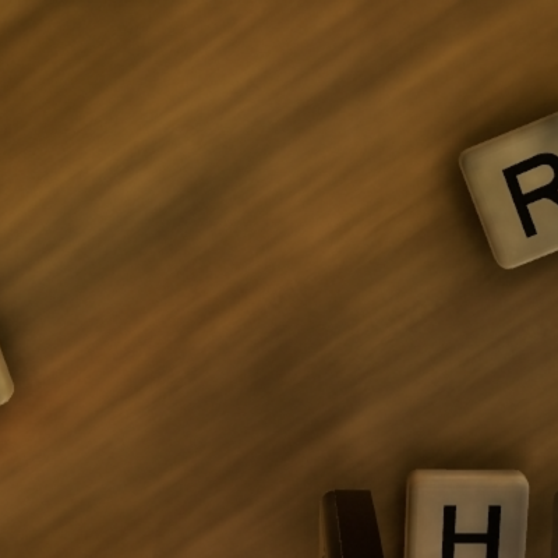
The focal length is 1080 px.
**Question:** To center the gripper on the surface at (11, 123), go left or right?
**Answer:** left

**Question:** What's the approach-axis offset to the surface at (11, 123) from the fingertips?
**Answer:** 0.9 centimetres

